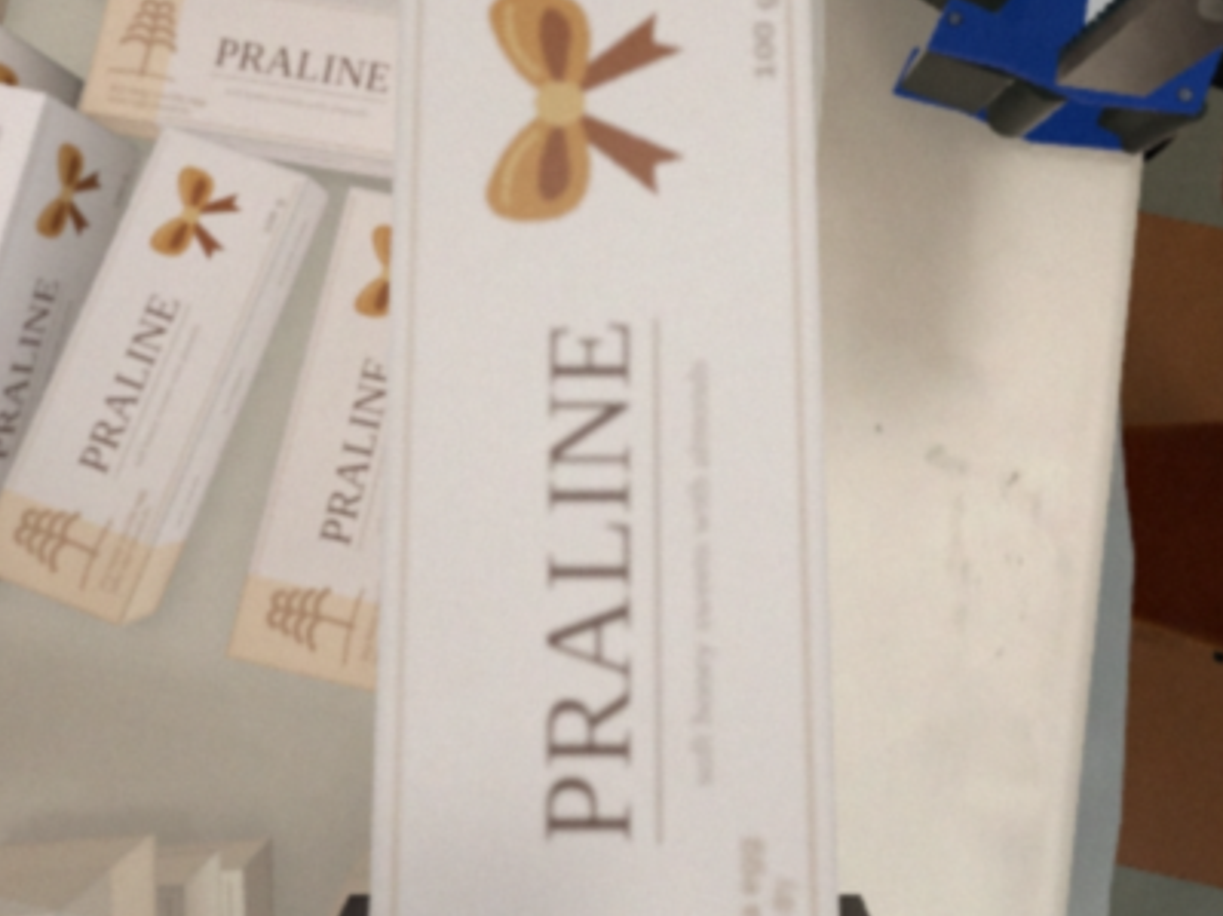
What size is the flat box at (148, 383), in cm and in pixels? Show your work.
True size: about 15.1 cm
Opposite edges: (57, 600), (245, 153)
Apparent size = sqrt((245 - 57)^2 + (600 - 153)^2) = 485 px
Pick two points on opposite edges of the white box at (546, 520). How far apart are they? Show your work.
True size: about 5.2 cm
Opposite edges: (383, 520), (827, 520)
Apparent size = 827 - 383 = 444 px
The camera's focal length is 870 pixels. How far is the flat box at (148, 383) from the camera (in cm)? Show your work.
Depth = focal length * true size / apparent size = 870 * 15.1 / 485 = 27.1 cm
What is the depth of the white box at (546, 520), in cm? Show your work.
Depth = focal length * true size / apparent size = 870 * 5.2 / 444 = 10.2 cm
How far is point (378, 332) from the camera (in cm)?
27.6
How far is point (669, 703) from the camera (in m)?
0.099
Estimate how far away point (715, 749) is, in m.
0.098
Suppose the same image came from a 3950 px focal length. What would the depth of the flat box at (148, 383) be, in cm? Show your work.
Depth = focal length * true size / apparent size = 3950 * 15.1 / 485 = 123.0 cm
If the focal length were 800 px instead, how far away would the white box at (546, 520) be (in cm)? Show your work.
Depth = focal length * true size / apparent size = 800 * 5.2 / 444 = 9.4 cm
